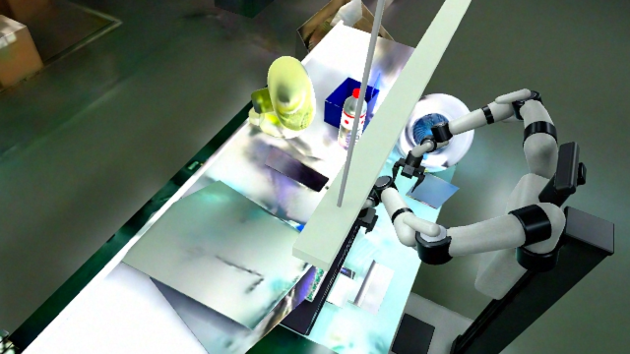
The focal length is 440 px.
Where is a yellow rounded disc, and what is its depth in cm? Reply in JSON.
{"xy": [286, 73], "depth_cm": 123.9}
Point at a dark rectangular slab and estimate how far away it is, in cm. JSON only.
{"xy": [286, 168], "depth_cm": 128.8}
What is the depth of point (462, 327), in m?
2.033
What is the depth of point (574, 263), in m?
1.198
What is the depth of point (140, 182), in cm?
270.0
